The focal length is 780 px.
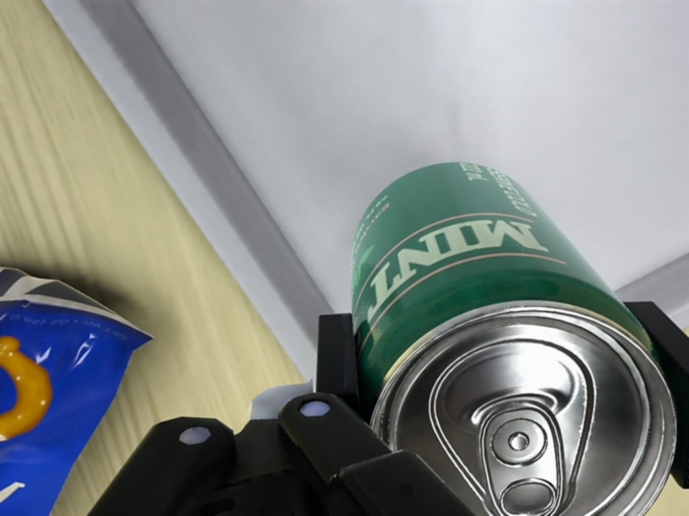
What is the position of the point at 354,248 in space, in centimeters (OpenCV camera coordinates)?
(0.3, -0.2, 21.0)

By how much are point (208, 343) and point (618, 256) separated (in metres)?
0.159

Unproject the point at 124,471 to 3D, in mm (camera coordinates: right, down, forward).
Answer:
(-30, 29, 108)

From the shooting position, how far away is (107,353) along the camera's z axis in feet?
0.901

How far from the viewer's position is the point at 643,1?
10.22 inches

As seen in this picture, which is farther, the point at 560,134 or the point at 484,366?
the point at 560,134

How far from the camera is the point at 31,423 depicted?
0.262 meters

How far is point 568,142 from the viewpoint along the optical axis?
0.276m

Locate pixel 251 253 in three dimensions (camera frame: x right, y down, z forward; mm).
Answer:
(-32, -2, 272)

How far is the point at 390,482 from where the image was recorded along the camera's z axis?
0.097m

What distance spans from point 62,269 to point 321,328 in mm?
170

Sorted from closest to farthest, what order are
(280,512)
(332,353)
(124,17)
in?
(280,512), (332,353), (124,17)

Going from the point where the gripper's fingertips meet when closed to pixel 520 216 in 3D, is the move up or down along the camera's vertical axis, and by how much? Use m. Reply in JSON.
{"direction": "up", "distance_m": 0.027}

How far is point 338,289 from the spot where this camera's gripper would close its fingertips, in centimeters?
12.5

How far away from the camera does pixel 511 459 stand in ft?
0.454

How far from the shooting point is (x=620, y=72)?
0.878ft

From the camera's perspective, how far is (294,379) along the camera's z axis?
311 millimetres

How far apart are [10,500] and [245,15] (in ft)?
0.632

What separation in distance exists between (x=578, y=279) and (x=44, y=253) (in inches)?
8.53

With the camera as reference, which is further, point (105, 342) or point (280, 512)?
point (105, 342)

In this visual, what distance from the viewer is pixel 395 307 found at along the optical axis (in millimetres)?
143

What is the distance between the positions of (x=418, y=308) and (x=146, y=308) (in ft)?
0.609

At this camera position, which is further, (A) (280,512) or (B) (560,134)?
(B) (560,134)

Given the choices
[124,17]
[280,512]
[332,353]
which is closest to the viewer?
[280,512]

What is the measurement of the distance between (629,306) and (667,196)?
5.48 inches

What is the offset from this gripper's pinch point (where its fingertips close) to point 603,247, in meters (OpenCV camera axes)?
(0.066, -0.022, 0.117)

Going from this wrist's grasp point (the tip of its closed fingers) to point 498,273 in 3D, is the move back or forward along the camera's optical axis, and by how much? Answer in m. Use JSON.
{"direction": "back", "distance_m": 0.038}
